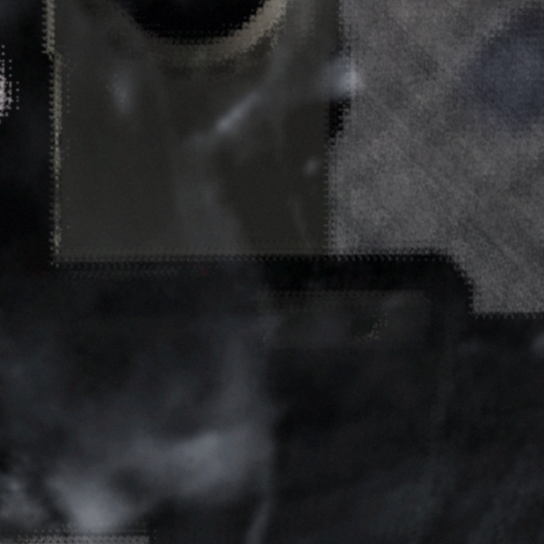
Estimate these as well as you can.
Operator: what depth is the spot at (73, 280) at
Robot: About 5.6 centimetres.
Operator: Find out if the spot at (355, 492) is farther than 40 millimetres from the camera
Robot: Yep.
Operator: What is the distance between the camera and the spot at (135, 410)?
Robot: About 6.1 centimetres from the camera.
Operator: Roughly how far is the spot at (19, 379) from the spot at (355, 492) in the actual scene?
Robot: Around 2.9 centimetres.
